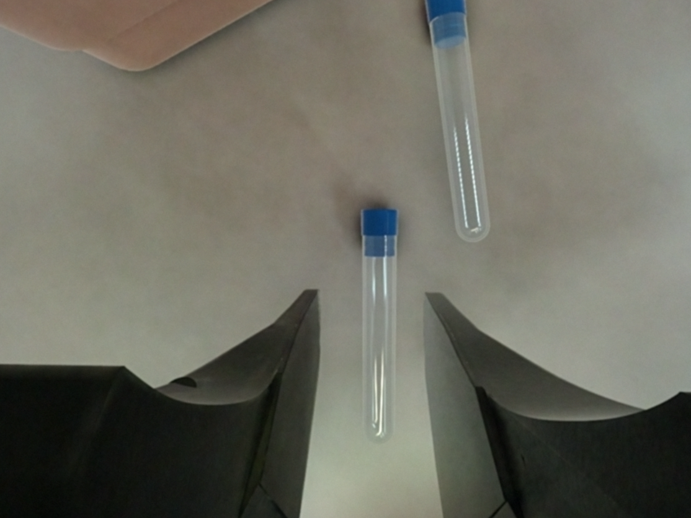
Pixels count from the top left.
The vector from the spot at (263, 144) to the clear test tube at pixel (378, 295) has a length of 7 centimetres.
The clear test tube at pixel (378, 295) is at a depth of 17 centimetres.
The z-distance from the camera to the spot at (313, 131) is 18 centimetres.
